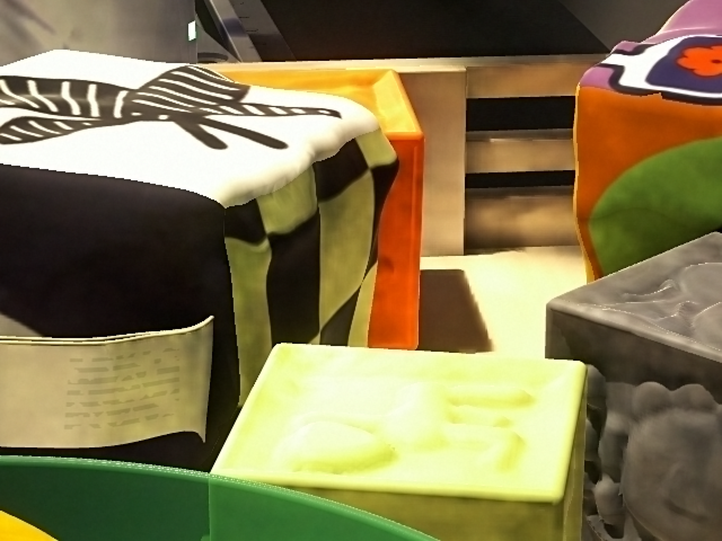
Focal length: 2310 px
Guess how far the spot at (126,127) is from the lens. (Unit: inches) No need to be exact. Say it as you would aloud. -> Seventeen inches.
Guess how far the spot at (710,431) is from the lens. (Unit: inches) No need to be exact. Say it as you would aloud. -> Sixteen inches.
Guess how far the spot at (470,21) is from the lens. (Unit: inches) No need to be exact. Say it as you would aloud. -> Forty-four inches.
